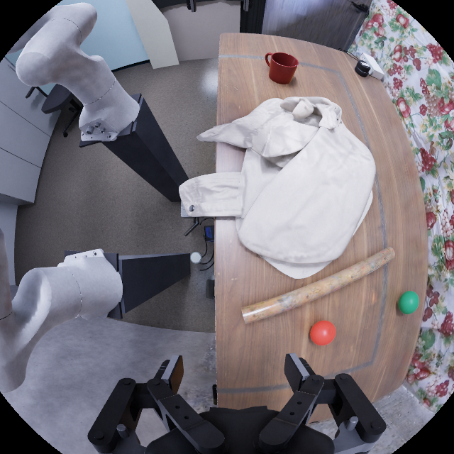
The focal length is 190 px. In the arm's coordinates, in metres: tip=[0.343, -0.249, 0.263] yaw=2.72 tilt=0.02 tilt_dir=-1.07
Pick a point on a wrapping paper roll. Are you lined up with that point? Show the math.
Wrapping paper roll: pixel (262, 308)
Where the gripper would land: (231, 292)
Gap right in the picture ≈ 0.065 m
Gap up in the picture ≈ -0.027 m
Picture right, in the arm's axes = (cos(yaw), sin(yaw)) = (cos(2.72), sin(2.72)) = (-0.912, 0.409)
Picture up, in the arm's axes = (-sin(yaw), cos(yaw)) = (-0.409, -0.912)
Move = gap right × picture right + gap up × picture up = 0.065 × (-0.912, 0.409) + (-0.027) × (-0.409, -0.912) = (-0.048, 0.051) m
Target = tip + move = (0.343, -0.249) + (-0.048, 0.051) = (0.295, -0.198) m
Length of the move = √((-0.048)² + 0.051²) = 0.070 m
Lined up (within 0.02 m)? 0.070 ≥ 0.02, so no
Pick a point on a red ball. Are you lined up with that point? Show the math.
Red ball: pixel (326, 331)
Where the gripper would land: (231, 292)
Gap right in the picture ≈ 0.211 m
Gap up in the picture ≈ -0.091 m
Picture right, in the arm's axes = (cos(yaw), sin(yaw)) = (cos(2.72), sin(2.72)) = (-0.912, 0.409)
Picture up, in the arm's axes = (-sin(yaw), cos(yaw)) = (-0.409, -0.912)
Move = gap right × picture right + gap up × picture up = 0.211 × (-0.912, 0.409) + (-0.091) × (-0.409, -0.912) = (-0.155, 0.169) m
Target = tip + move = (0.343, -0.249) + (-0.155, 0.169) = (0.188, -0.080) m
Length of the move = √((-0.155)² + 0.169²) = 0.229 m
Lined up (within 0.02 m)? 0.229 ≥ 0.02, so no
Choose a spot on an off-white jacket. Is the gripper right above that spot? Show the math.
Off-white jacket: pixel (303, 169)
Where the gripper would land: (231, 292)
Gap right in the picture ≈ 0.139 m
Gap up in the picture ≈ 0.248 m
Picture right, in the arm's axes = (cos(yaw), sin(yaw)) = (cos(2.72), sin(2.72)) = (-0.912, 0.409)
Picture up, in the arm's axes = (-sin(yaw), cos(yaw)) = (-0.409, -0.912)
Move = gap right × picture right + gap up × picture up = 0.139 × (-0.912, 0.409) + 0.248 × (-0.409, -0.912) = (-0.228, -0.169) m
Target = tip + move = (0.343, -0.249) + (-0.228, -0.169) = (0.115, -0.418) m
Length of the move = √((-0.228)² + (-0.169)²) = 0.284 m
Lined up (within 0.02 m)? 0.284 ≥ 0.02, so no
